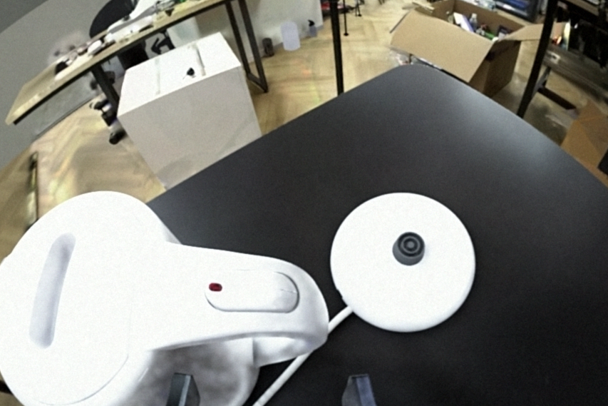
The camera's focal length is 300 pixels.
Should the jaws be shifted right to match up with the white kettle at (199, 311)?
No

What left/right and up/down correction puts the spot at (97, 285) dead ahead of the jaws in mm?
72 millimeters left, then 34 millimeters up

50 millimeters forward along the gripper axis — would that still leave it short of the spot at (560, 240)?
Yes

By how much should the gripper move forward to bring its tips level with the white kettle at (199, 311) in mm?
Roughly 9 millimeters

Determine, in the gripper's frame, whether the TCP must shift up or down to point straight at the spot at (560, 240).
Down

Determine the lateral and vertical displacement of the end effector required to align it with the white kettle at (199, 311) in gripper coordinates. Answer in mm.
26 millimeters left, then 32 millimeters up

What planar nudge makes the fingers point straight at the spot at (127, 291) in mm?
56 millimeters left, then 34 millimeters up

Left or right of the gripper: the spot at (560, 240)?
Right

